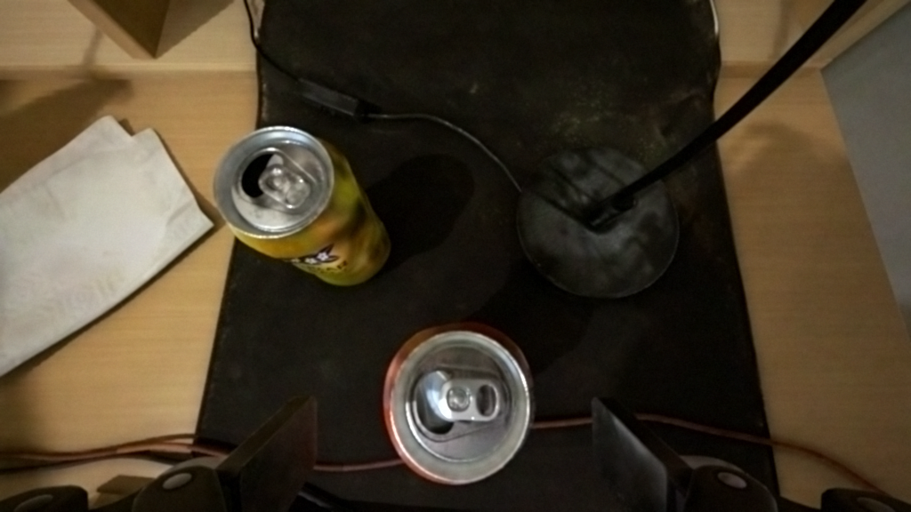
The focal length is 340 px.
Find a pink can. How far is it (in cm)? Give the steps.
Position in the image: (451, 438)
Edge pixels: (386, 421), (533, 384)
Size in pixels = √((533 - 386)² + (421 - 384)²) = 152 px
Real size ≈ 6.2 cm
Depth = focal length · real size / size in pixels = 340 · 6.2 / 152 = 13.9 cm
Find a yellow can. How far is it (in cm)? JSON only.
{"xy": [293, 203], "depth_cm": 15.4}
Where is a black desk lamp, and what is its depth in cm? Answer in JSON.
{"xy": [583, 249], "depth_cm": 24.8}
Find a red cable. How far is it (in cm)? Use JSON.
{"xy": [767, 441], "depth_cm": 23.3}
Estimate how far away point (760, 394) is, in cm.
24.4
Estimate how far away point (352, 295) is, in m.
0.26
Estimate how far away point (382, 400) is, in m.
0.24
